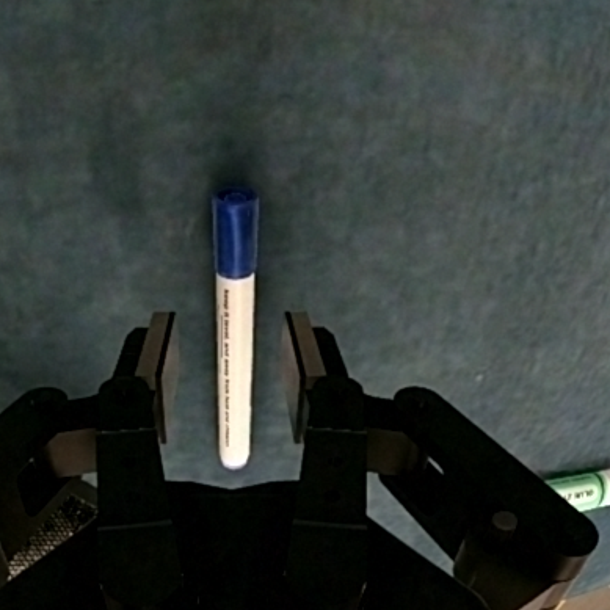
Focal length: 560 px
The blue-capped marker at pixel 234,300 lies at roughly twenty-one centimetres from the camera.
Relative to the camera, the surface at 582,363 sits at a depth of twenty-nine centimetres.
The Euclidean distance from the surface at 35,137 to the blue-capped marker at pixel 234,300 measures ten centimetres.
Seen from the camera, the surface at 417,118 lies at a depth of twenty centimetres.
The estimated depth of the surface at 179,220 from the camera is twenty-one centimetres.
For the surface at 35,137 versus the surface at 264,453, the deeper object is the surface at 264,453.
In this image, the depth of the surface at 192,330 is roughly twenty-four centimetres.
